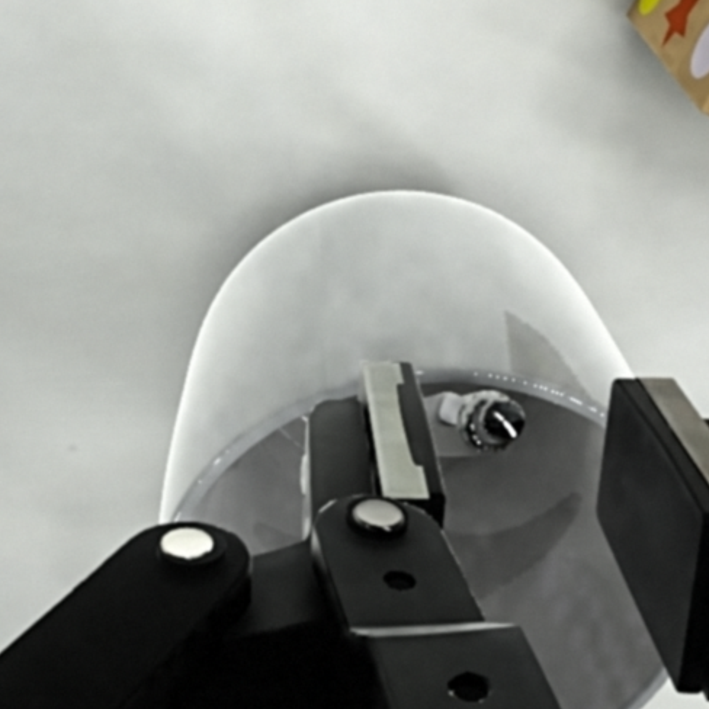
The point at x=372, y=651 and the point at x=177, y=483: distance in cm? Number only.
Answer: 11.4
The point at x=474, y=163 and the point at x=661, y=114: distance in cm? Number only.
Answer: 4.0
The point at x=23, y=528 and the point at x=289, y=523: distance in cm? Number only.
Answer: 8.2
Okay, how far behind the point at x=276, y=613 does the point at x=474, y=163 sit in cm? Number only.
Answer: 16.2
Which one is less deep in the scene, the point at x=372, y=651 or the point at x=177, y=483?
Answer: point at x=372, y=651
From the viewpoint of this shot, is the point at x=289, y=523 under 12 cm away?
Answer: No
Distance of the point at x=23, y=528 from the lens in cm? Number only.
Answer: 32.4
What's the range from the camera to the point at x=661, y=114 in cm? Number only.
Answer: 27.5
